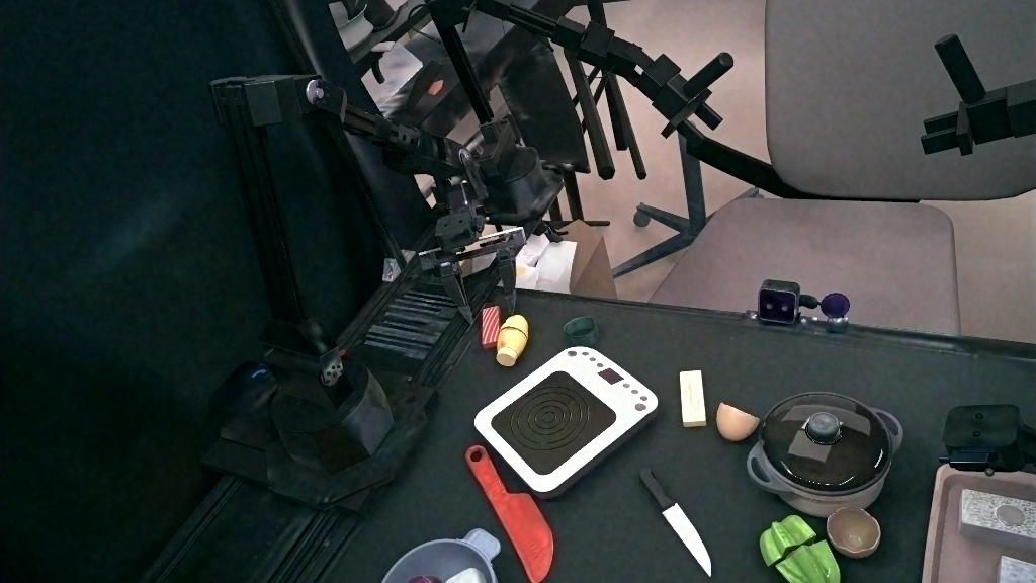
How wide is the white toy stove at (542, 439), so I know how far to open the claw?
[1] 7.1 inches [2] 3.4 inches
=> 1
Order the green toy at (790, 548) and the white toy stove at (542, 439) by distance to the camera: which is closest?
[1] the green toy [2] the white toy stove
=> 1
